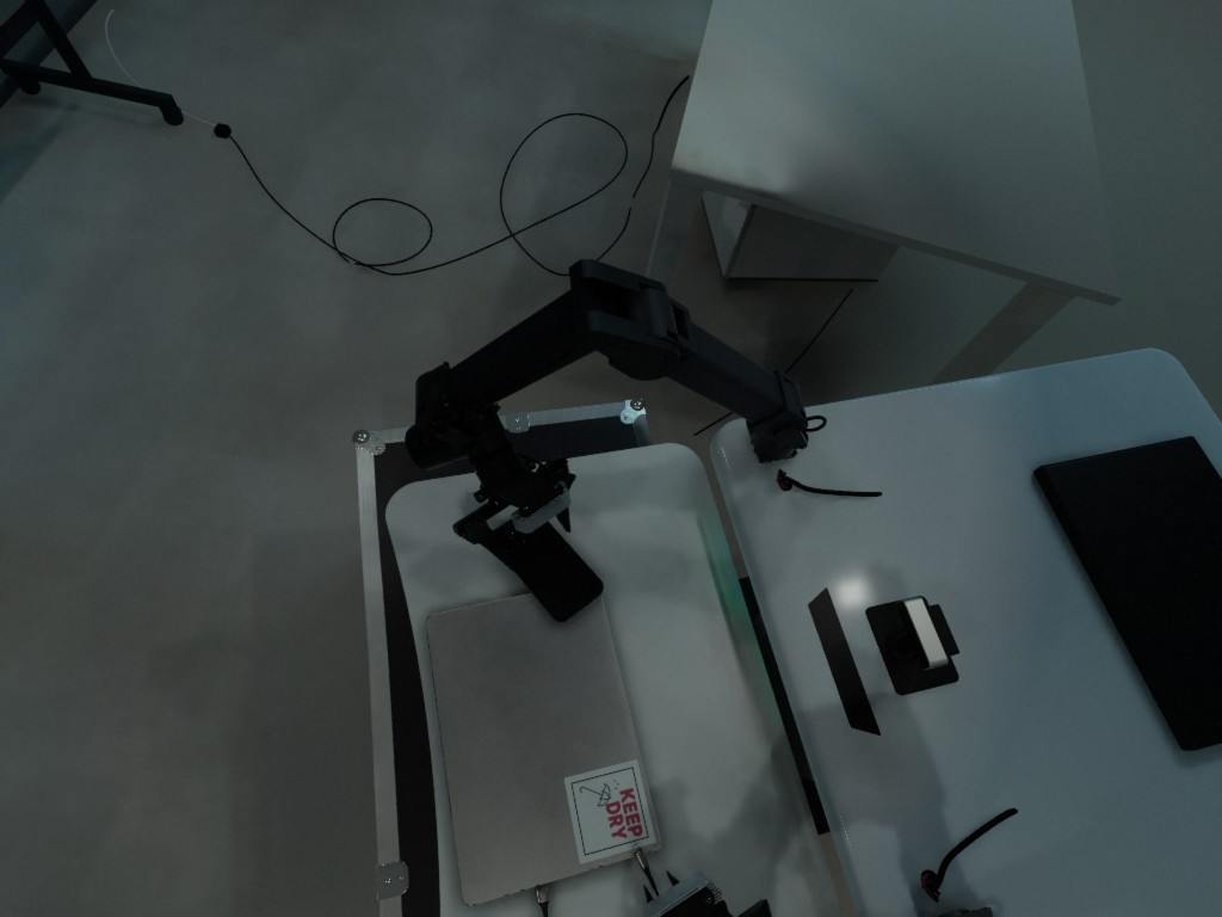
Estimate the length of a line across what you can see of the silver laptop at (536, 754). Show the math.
True size ≈ 22.8 cm
Edges: (445, 773), (635, 735)
Size in the image = √((635 − 445)² + (773 − 735)²) = 194 px
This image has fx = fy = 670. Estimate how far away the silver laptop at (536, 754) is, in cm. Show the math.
Distance from the camera = focal length × true size ÷ size in the image = 670 × 22.8 ÷ 194 = 78.7 cm
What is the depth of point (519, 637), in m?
0.86
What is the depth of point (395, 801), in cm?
93.8
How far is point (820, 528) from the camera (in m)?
0.91
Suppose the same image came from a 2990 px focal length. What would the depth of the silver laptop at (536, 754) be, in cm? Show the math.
Distance from the camera = focal length × true size ÷ size in the image = 2990 × 22.8 ÷ 194 = 351.4 cm
